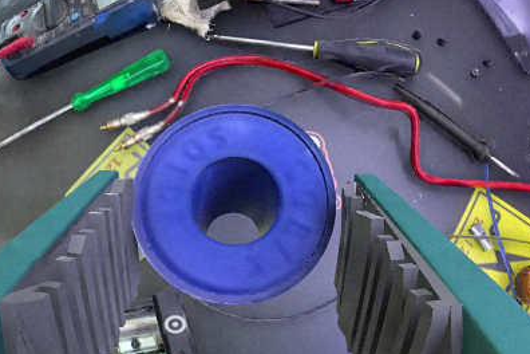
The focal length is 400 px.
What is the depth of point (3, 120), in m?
0.357
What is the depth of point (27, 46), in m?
0.335
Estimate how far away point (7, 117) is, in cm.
35.8
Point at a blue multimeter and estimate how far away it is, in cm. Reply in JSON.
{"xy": [40, 28], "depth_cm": 34.6}
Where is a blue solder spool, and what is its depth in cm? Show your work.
Pixel: (296, 179)
Edges: (133, 204), (335, 204)
Span in the image = 335 - 133 = 202 px
Actual span ≈ 3.9 cm
Depth = focal length · actual span / span in the image = 400 · 3.9 / 202 = 7.7 cm
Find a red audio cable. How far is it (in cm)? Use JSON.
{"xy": [414, 130], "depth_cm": 27.6}
